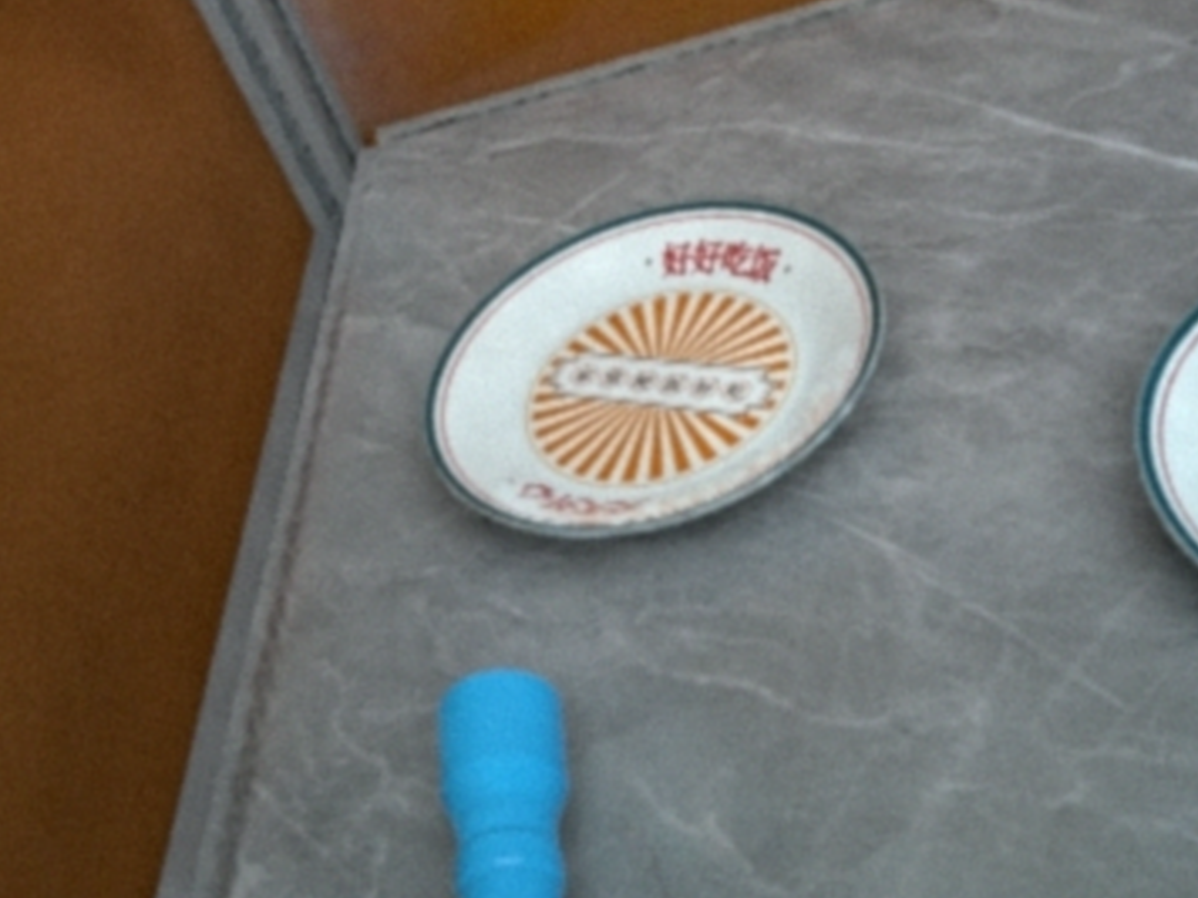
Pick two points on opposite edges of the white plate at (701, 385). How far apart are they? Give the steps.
Physical size: about 17.7 cm
Opposite edges: (438, 475), (867, 260)
Size in pixels = sqrt((867 - 438)^2 + (475 - 260)^2) = 480 px
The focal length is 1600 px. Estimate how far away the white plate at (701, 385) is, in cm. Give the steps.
Depth = focal length * physical size / size in pixels = 1600 * 17.7 / 480 = 59.0 cm
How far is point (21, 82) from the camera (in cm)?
60.4
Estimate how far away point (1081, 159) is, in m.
0.633
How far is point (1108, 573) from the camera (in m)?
0.478
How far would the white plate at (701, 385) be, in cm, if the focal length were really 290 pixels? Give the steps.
Depth = focal length * physical size / size in pixels = 290 * 17.7 / 480 = 10.7 cm
